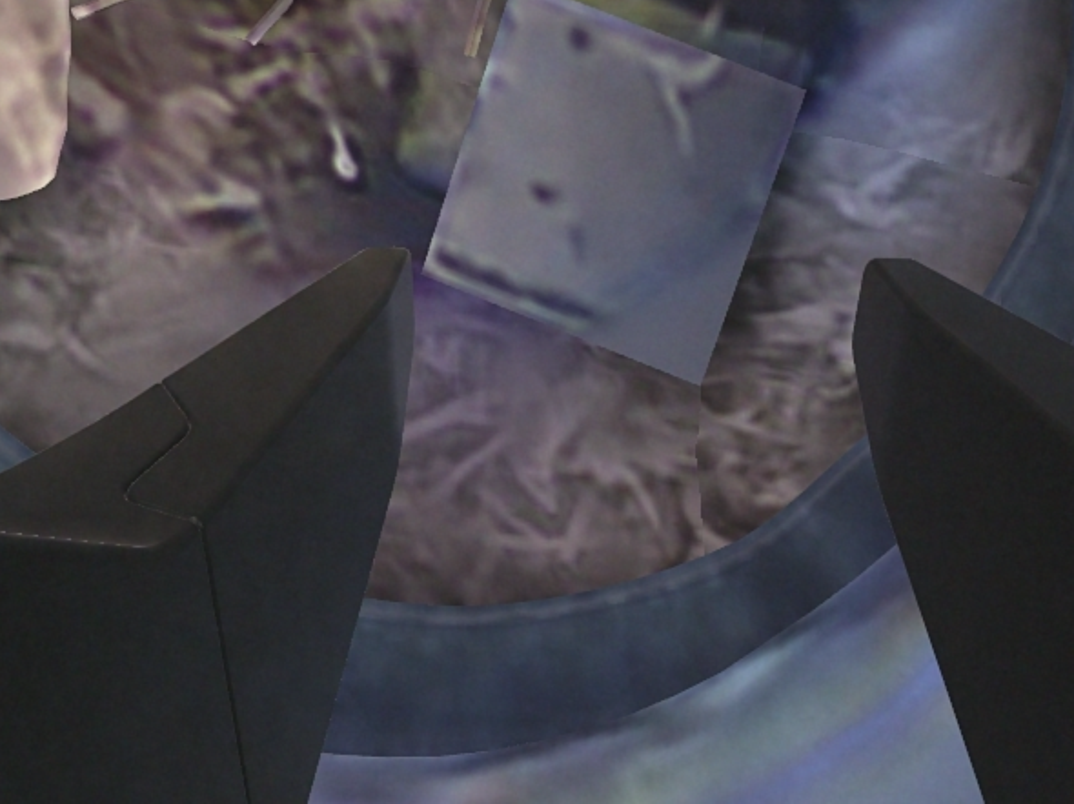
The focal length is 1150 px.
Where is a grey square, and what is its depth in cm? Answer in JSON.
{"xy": [628, 126], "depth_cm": 34.2}
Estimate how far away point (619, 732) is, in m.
0.27
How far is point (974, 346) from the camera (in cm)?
8.6
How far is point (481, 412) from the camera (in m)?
0.40
